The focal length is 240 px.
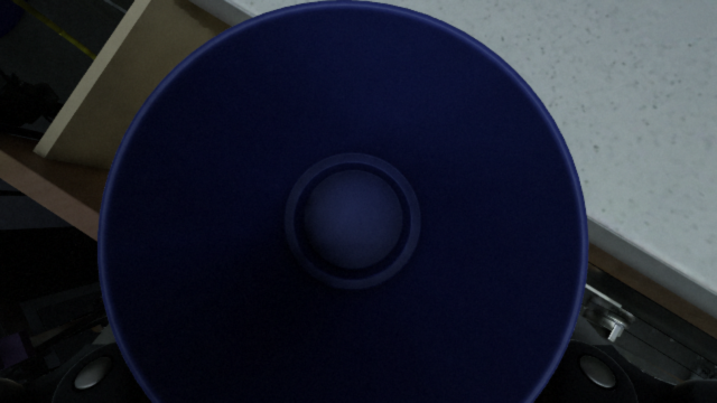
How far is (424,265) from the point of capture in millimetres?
85

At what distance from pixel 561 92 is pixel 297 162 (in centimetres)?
16.0

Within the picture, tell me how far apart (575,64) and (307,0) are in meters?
0.16

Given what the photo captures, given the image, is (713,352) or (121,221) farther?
(713,352)

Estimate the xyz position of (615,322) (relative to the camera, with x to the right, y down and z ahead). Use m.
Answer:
(0.328, 0.155, 0.307)

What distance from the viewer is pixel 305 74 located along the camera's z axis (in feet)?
0.17

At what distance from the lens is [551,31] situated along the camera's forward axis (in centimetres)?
14.3

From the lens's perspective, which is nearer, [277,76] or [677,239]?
[277,76]

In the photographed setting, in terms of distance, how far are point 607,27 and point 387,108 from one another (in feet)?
0.59

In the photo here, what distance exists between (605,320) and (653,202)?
0.28 meters

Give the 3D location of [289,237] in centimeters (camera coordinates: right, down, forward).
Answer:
(-2.8, 1.5, 9.7)

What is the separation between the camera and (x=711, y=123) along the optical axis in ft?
0.46

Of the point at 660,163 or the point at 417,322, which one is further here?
the point at 660,163

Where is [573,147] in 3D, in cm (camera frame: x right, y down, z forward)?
(12.5, -3.2, 14.0)

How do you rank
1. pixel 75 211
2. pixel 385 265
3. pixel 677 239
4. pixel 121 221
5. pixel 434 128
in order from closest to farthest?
pixel 121 221
pixel 434 128
pixel 385 265
pixel 677 239
pixel 75 211

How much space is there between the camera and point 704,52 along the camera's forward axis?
14.1cm

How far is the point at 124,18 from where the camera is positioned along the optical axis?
0.687ft

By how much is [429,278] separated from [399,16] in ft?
0.23

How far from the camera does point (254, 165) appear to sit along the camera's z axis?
0.07m

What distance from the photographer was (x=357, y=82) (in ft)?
0.19

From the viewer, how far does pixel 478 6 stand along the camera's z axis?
14.4 cm

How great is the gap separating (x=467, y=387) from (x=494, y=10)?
0.19 m

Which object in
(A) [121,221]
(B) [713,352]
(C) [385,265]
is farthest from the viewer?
(B) [713,352]
